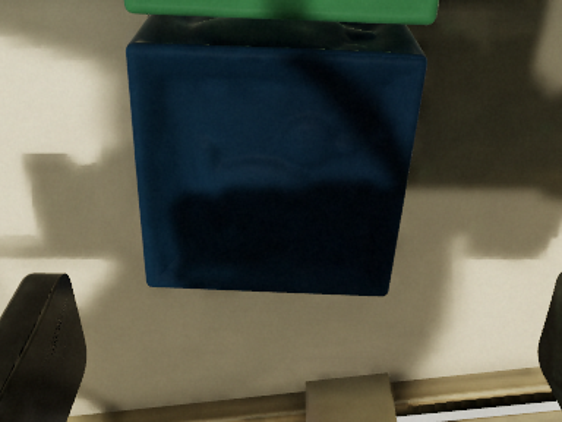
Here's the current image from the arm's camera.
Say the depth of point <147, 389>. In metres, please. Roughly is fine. 0.23 m
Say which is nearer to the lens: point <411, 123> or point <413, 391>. Point <411, 123>
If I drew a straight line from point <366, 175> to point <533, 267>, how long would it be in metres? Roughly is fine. 0.10 m
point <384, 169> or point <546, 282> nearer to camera Point <384, 169>
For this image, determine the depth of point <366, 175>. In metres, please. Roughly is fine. 0.13 m
